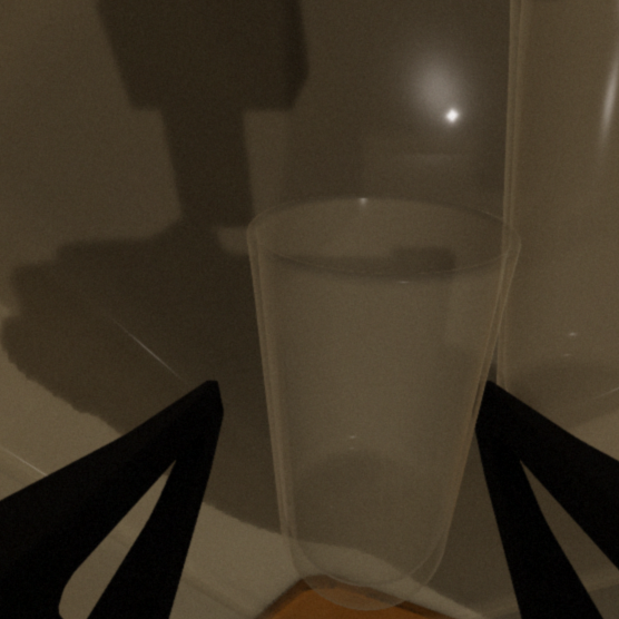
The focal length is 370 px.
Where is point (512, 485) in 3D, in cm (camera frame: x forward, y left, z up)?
(8.7, -5.0, -4.4)

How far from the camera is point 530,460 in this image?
74 mm

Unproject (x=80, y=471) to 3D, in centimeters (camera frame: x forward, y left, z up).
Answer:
(6.9, 3.9, -2.9)

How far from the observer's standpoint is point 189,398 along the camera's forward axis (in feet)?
0.325

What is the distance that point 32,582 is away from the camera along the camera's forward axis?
0.053 metres

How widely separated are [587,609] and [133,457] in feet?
0.314

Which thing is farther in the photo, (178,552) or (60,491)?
(178,552)

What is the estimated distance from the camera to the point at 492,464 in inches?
3.65

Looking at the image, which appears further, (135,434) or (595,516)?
(135,434)

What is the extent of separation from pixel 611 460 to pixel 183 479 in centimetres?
9.5

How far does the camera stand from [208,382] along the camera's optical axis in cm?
11.0

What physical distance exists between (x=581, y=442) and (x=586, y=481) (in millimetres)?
12

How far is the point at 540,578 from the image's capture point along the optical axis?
7.6 centimetres

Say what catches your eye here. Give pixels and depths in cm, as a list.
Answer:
- clear glass (401, 422): 7.7 cm

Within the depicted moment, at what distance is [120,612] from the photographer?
84 millimetres

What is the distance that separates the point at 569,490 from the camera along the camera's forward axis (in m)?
0.062

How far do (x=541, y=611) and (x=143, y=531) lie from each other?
0.292 feet
